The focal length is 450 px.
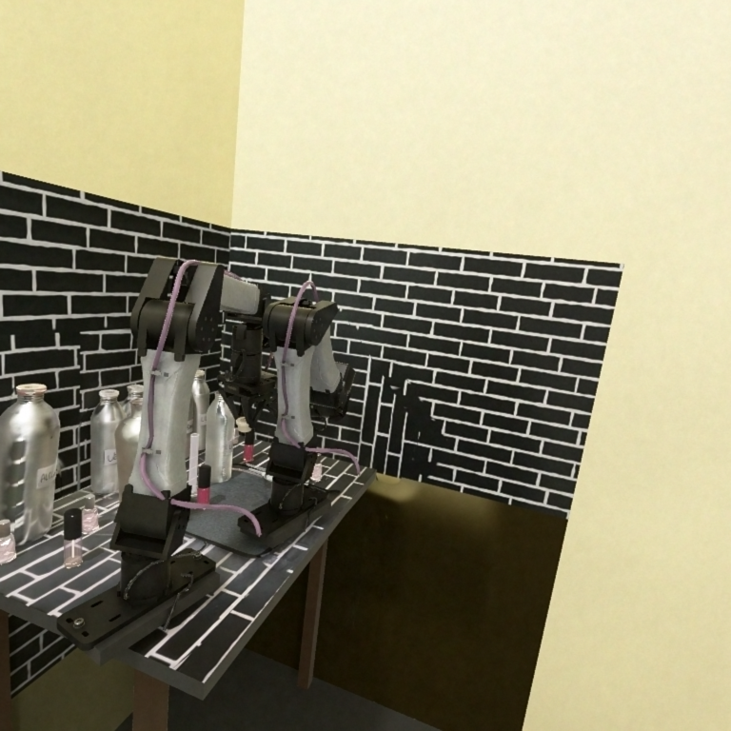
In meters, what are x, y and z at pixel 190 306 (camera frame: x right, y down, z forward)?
(-0.230, -0.078, 0.587)

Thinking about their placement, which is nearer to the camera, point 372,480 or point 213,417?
point 213,417

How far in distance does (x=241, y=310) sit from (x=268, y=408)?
15.40 inches

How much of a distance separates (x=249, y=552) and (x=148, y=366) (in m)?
0.398

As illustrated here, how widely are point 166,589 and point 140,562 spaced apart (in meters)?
0.059

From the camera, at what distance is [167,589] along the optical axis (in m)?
0.612

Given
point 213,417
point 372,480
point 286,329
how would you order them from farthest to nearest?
point 372,480 > point 213,417 > point 286,329

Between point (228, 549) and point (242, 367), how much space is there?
1.061 ft

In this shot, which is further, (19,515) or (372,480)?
(372,480)

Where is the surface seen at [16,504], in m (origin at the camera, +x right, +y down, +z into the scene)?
(-0.571, 0.228, 0.730)

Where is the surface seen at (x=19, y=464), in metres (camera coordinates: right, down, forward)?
(-0.563, 0.162, 0.724)

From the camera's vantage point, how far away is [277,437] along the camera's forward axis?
84.3 centimetres

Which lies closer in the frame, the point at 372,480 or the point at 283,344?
the point at 283,344

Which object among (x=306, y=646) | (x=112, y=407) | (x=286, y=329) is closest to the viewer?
(x=286, y=329)

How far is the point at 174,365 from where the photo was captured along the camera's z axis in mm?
580

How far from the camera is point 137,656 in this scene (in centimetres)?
57.0

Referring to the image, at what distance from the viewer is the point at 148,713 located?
2.128 feet

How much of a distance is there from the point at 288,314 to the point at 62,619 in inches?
20.13

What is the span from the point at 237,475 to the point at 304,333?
1.658 feet

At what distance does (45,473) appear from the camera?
755 mm

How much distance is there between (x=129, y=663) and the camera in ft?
1.891

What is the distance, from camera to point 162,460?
59.0cm

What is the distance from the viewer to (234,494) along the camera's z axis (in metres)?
0.986
